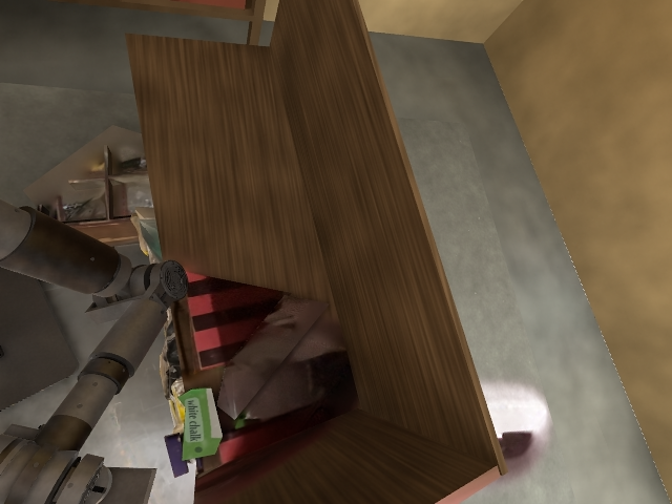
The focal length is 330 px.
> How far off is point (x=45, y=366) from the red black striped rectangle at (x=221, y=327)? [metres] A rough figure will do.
0.73 m.
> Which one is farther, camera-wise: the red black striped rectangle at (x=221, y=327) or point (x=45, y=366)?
Point (x=45, y=366).
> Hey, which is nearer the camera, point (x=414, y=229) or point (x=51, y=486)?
Point (x=51, y=486).
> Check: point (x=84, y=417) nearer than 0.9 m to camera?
Yes.
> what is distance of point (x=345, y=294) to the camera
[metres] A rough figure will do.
0.80 m.
